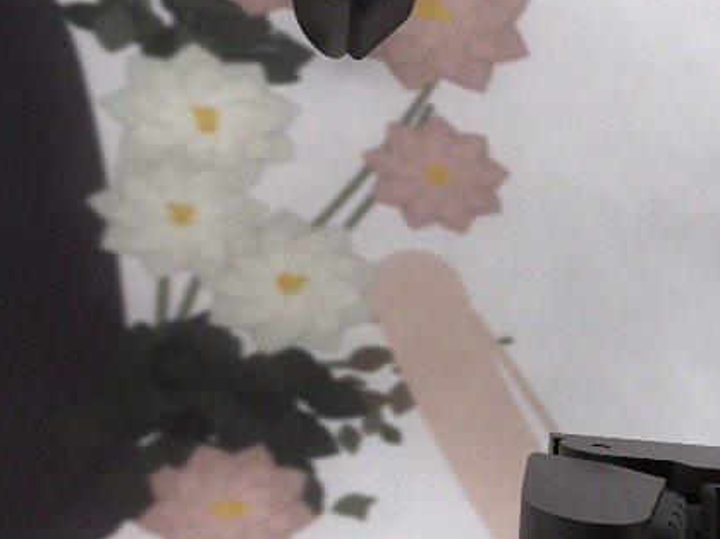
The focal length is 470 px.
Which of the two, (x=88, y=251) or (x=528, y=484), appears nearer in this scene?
(x=528, y=484)

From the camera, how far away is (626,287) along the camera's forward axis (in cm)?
11.0

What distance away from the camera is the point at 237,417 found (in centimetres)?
11.1

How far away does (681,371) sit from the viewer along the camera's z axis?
0.11 metres

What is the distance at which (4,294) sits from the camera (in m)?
0.11

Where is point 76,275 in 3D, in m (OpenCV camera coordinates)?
(-0.055, 0.001, 0.113)

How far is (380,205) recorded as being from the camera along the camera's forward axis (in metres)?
0.11

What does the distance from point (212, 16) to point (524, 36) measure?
7.3cm

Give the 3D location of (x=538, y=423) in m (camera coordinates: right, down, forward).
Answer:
(0.045, 0.038, 0.109)

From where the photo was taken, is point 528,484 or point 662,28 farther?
point 662,28

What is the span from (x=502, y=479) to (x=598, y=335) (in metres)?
0.04

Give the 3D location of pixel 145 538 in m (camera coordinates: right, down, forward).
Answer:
(-0.042, 0.056, 0.111)

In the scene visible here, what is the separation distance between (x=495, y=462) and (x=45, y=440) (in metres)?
0.10

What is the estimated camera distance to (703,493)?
0.05m

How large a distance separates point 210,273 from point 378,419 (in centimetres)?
5.0

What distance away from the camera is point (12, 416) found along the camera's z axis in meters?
0.11

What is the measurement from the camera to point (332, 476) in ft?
0.36

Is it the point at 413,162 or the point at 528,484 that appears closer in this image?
the point at 528,484

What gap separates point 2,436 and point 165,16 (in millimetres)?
93

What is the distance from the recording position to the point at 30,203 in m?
0.11

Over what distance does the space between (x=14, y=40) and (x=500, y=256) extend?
113 mm
